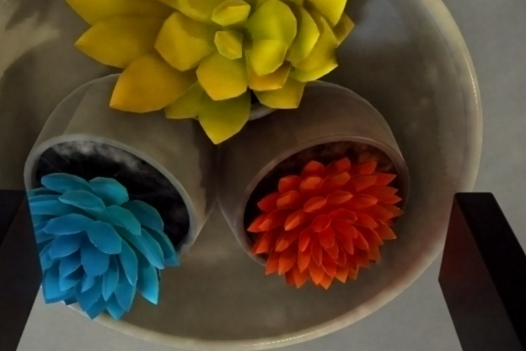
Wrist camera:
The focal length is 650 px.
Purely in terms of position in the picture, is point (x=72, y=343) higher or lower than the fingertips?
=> lower
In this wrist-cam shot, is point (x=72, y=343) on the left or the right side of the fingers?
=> left
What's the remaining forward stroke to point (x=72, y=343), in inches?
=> 4.8 inches
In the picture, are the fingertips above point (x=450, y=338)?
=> yes
